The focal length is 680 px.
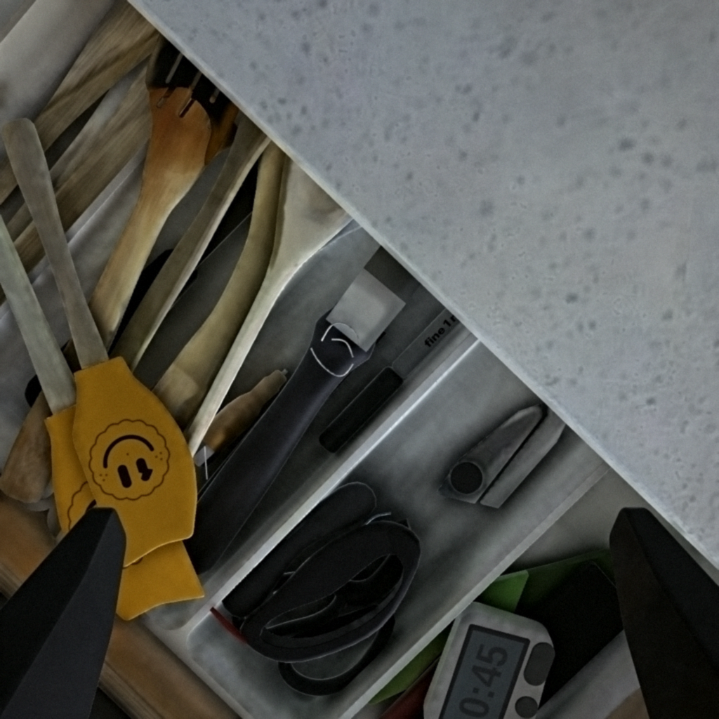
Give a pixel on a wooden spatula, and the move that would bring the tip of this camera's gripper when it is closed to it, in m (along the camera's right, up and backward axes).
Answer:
(172, 137), offset (-0.095, 0.140, -0.222)

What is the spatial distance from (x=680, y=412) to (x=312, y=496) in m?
0.190

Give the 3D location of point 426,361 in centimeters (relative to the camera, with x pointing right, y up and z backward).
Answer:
(3.7, -0.1, -37.4)

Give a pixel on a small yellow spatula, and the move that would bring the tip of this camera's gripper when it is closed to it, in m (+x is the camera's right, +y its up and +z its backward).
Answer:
(139, 469), offset (-0.109, -0.025, -0.212)

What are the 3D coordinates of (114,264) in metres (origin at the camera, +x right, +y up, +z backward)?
(-0.125, 0.049, -0.348)

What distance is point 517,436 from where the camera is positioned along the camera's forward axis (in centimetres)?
37.9

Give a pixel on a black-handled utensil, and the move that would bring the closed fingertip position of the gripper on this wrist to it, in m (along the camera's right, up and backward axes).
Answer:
(379, 286), offset (0.008, 0.065, -0.219)

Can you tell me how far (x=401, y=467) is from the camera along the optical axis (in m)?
0.395

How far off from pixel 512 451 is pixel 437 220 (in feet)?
0.619

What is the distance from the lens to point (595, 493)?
0.388m

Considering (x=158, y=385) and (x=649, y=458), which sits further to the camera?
(x=158, y=385)

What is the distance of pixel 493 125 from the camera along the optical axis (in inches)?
8.93

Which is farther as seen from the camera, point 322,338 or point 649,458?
point 322,338

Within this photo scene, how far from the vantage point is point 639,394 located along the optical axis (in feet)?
0.755

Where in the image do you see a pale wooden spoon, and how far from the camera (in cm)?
(300, 198), 32.3 cm

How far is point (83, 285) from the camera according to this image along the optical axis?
394mm

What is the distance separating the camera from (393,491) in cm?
39.6

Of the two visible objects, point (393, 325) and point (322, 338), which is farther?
point (393, 325)

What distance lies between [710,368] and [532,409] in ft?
0.503

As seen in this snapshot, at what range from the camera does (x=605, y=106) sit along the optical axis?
22.4cm

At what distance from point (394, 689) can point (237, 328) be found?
0.228 meters
